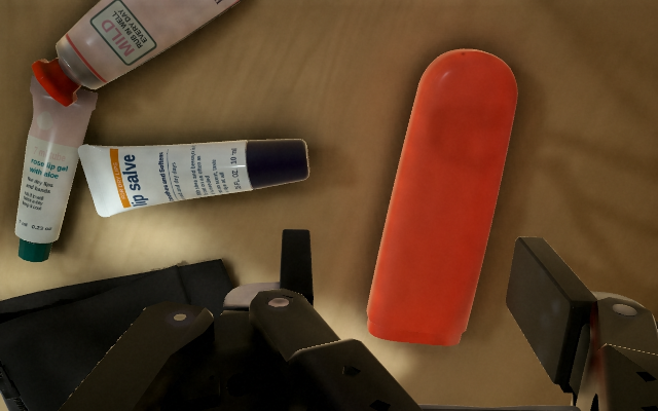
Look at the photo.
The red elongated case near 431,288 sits 9.5 in from the camera.
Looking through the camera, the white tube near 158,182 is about 8.8 in away.
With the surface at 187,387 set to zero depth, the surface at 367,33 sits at 4.3 in.
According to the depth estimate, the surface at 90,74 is 8.1 in from the camera.
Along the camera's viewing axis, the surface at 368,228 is 9.9 in out.
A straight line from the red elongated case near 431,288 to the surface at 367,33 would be 4.0 in long.
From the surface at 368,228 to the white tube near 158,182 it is 3.4 in.
